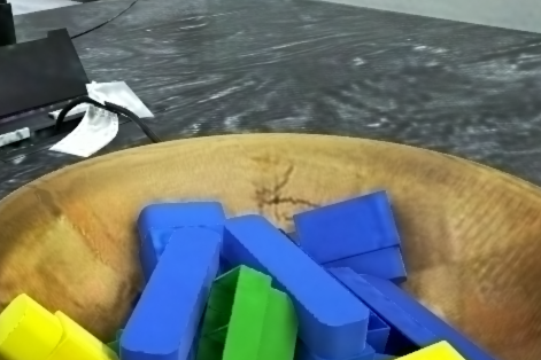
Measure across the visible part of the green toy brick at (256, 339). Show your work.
Actual size ~ 4.9 cm
Endpoints: (202, 328), (295, 348)
Size in pixels = sqrt((295 - 202)**2 + (348 - 328)**2) = 95 px
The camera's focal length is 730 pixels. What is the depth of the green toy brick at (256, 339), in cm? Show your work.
Distance from the camera = focal length * actual size / size in pixels = 730 * 4.9 / 95 = 37.7 cm
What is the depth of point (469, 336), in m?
0.439
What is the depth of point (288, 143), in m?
0.528
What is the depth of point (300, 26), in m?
1.268
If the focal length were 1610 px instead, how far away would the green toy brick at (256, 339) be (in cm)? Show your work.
Distance from the camera = focal length * actual size / size in pixels = 1610 * 4.9 / 95 = 83.0 cm
